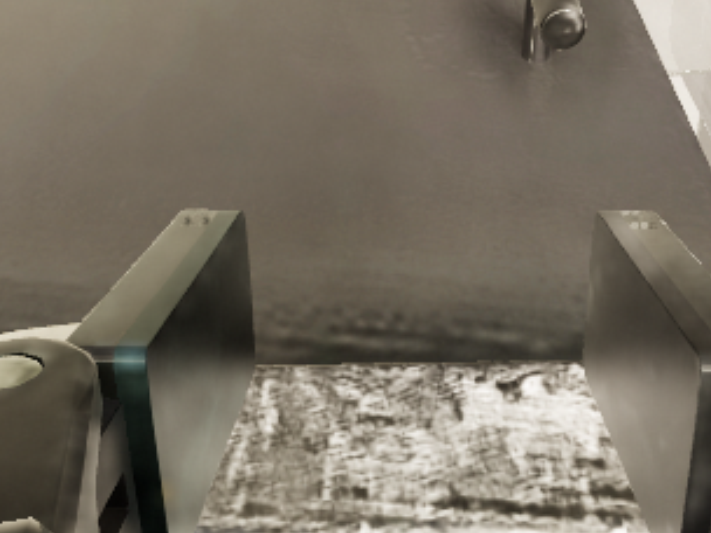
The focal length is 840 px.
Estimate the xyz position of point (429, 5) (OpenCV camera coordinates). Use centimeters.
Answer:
(2.6, -9.0, 28.5)

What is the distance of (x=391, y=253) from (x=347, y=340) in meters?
0.03

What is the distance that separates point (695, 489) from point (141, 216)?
16.7 centimetres

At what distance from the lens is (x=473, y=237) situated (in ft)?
0.64

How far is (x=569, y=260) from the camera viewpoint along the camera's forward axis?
0.614ft

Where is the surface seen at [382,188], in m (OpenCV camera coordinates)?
(0.007, -0.020, 0.211)

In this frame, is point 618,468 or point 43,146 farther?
point 43,146

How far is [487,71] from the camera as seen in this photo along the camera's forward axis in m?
0.25

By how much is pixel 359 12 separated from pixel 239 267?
0.21 meters

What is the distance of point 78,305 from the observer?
0.19 metres

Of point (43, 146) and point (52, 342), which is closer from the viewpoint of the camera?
point (52, 342)

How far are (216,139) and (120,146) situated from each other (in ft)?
0.09

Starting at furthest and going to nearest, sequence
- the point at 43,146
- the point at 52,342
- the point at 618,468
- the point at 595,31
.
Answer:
the point at 595,31 → the point at 43,146 → the point at 618,468 → the point at 52,342

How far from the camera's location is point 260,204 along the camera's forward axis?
0.689ft

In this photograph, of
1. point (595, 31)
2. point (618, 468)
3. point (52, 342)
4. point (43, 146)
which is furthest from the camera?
point (595, 31)

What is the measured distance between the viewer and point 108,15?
11.56 inches

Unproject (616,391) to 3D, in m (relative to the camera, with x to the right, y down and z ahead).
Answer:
(0.028, 0.013, 0.088)

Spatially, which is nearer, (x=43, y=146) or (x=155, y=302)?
(x=155, y=302)

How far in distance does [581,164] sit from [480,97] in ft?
0.14

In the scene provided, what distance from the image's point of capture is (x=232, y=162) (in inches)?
8.82

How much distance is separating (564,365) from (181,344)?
0.295ft

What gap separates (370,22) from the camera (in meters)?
0.28

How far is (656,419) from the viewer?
7.4cm
